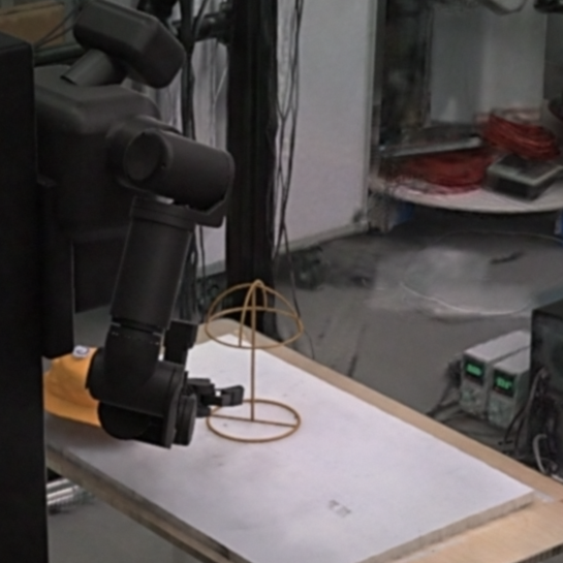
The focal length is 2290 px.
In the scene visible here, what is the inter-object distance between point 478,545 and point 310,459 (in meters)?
0.352

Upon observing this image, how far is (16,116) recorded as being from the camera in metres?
3.123

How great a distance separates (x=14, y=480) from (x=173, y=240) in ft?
1.538

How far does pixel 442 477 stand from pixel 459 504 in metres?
0.092

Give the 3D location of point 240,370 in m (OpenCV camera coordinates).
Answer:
(-0.073, 0.157, 4.056)

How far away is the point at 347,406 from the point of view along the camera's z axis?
3922 millimetres

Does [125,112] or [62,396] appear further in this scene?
[62,396]

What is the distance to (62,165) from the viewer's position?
3169mm

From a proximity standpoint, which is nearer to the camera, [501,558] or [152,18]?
[152,18]

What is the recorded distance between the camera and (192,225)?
3124 mm

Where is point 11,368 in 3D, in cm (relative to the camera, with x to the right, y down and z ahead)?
(-38.3, 12.3, 324.9)

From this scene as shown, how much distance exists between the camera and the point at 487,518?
11.782 feet

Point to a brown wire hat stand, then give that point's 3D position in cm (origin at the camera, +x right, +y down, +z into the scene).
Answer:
(249, 400), at (-5.5, 20.4, 393.1)

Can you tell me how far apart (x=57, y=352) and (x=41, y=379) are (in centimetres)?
5.2

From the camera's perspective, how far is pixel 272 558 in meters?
3.433

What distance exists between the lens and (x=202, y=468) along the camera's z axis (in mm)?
3702

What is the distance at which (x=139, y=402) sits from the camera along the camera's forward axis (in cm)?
314.6

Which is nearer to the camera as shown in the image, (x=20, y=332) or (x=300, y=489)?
(x=20, y=332)
